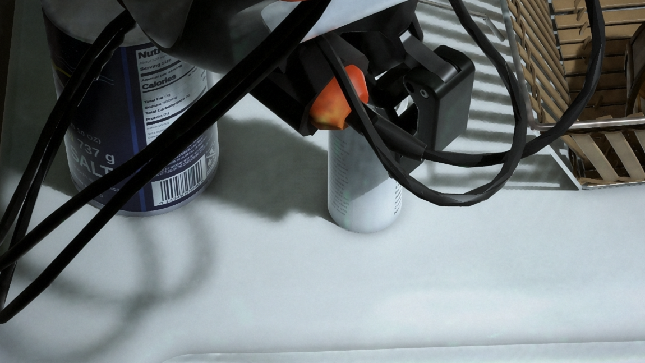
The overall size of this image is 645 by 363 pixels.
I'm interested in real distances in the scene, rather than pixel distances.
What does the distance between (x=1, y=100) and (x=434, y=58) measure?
1137 mm

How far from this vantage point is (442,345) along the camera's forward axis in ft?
3.178

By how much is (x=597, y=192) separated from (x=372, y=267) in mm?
136

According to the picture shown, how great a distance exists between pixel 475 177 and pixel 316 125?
28.0 cm

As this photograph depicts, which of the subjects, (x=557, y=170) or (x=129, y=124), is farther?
(x=557, y=170)

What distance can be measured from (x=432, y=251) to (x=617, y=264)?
0.100 m

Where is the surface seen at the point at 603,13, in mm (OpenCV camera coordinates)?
(169, -101, 1092)

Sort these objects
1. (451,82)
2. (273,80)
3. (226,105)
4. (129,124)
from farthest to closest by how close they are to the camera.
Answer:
1. (129,124)
2. (451,82)
3. (273,80)
4. (226,105)

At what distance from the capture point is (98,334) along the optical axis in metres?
0.961

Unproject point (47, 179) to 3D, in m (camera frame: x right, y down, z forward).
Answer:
(-0.155, -0.001, 1.024)

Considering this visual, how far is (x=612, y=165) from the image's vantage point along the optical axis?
1013 mm

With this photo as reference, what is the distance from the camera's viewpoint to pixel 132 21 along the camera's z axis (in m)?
0.789

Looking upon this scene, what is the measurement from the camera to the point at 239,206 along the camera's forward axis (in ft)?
3.307

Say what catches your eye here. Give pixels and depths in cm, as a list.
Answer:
- slatted basket [539,5]: 106.2 cm

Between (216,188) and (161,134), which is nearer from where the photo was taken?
(161,134)

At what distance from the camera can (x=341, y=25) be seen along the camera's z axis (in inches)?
26.47

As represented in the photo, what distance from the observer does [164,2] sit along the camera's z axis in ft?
2.083

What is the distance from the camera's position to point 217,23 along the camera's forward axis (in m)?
0.620
